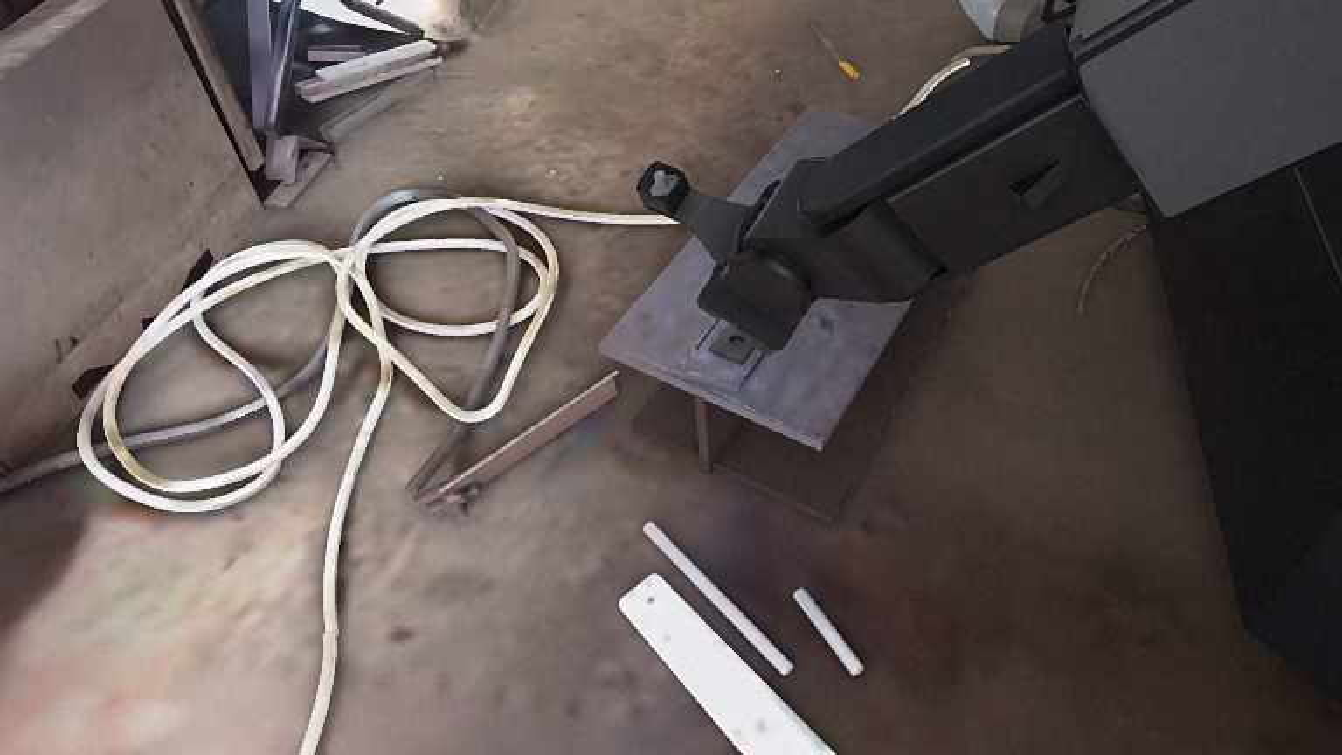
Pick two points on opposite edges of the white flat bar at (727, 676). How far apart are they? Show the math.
Physical size ≈ 4.3 cm
Edges: (700, 703), (744, 661)
Size in the image = √((744 − 700)² + (703 − 661)²) = 61 px
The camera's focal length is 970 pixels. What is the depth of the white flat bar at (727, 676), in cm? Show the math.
Depth = focal length × physical size / size in the image = 970 × 4.3 / 61 = 68.4 cm
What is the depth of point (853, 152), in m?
0.497
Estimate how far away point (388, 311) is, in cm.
94.8
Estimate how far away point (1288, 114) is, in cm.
36.0
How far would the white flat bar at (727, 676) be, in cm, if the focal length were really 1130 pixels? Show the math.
Depth = focal length × physical size / size in the image = 1130 × 4.3 / 61 = 79.7 cm
